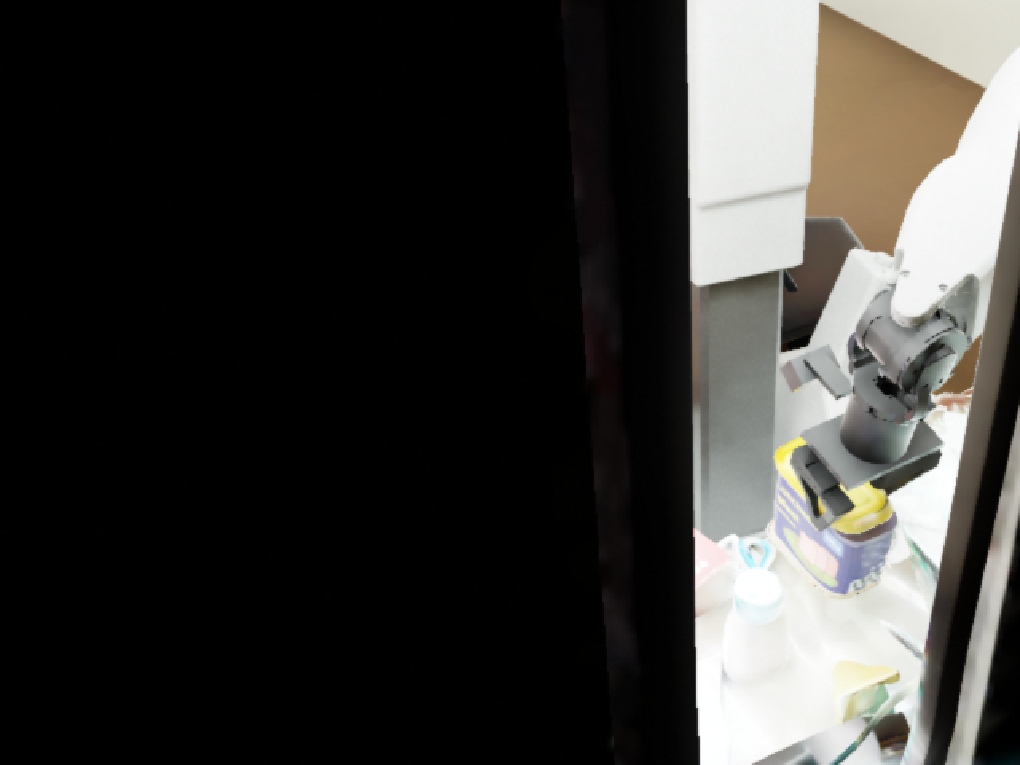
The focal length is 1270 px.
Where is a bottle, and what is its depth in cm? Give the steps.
Location: (756, 649)
Edge pixels: (723, 645), (790, 641)
Size in the image = sqrt((790 - 723)^2 + (645 - 641)^2) = 67 px
True size: about 6.0 cm
Distance from the camera = focal length * true size / size in the image = 1270 * 6.0 / 67 = 113.7 cm
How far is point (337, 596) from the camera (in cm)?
58.9
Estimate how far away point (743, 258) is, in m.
1.659
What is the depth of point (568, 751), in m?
0.728
